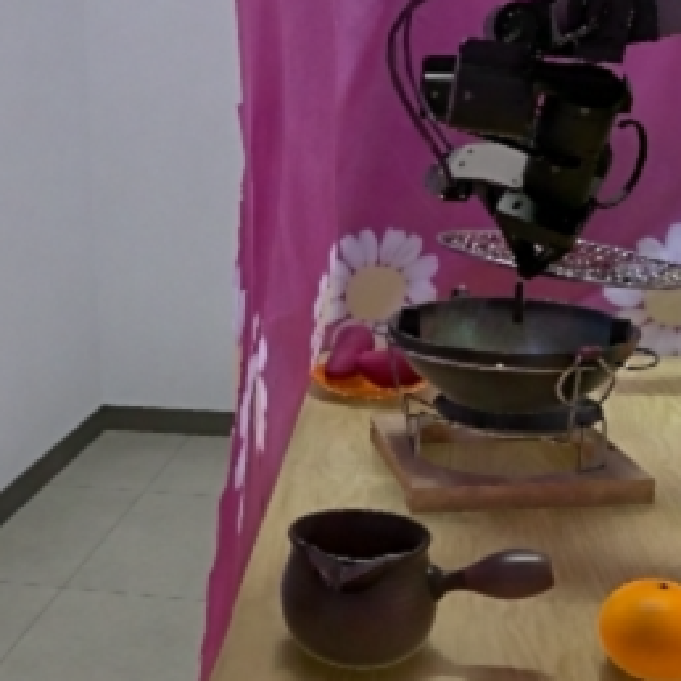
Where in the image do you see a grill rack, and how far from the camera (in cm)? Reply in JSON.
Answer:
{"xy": [632, 286], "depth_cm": 102.7}

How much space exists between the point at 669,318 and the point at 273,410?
0.664m

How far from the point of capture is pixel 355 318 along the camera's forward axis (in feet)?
5.274

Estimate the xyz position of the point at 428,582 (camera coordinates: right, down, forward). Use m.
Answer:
(0.058, 0.162, 0.775)

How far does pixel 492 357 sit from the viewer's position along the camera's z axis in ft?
3.298

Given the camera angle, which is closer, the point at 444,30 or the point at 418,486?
the point at 418,486

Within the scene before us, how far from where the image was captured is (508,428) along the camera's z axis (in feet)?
3.571

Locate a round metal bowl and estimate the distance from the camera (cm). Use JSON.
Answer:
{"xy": [552, 368], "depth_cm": 100.8}

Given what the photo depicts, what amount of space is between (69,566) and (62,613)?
9.33 inches

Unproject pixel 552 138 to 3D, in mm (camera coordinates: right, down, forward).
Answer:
(163, -156, 900)

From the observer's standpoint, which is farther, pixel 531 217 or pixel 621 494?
pixel 621 494

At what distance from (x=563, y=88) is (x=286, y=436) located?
51.5 cm

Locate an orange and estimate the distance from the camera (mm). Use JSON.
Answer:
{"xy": [663, 648], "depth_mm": 739}

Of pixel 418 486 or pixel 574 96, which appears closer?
pixel 574 96

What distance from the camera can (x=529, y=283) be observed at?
62.16 inches

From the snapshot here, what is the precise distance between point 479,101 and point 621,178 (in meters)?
0.724

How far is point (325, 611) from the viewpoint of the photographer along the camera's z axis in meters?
0.750

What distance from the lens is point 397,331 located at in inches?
42.46

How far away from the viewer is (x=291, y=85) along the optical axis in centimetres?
113.4

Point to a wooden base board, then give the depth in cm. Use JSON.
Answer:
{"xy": [421, 489], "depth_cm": 103.5}

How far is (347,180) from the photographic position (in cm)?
154.0

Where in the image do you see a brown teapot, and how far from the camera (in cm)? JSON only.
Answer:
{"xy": [349, 595], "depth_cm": 74.7}
